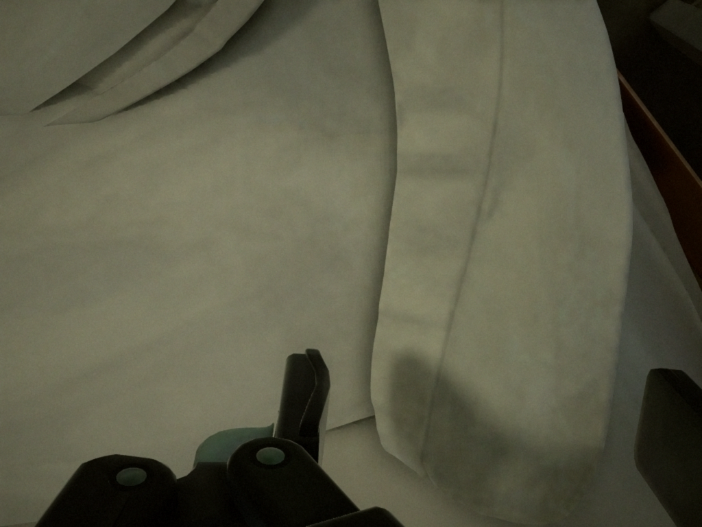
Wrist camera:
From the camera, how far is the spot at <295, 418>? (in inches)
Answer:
5.3
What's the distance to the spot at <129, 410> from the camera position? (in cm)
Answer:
21.3
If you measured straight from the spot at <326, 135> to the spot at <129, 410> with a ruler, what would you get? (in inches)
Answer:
3.4
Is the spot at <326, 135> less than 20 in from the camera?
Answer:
yes
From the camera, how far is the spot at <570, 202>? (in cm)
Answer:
17.5
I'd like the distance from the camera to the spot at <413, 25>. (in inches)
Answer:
6.7
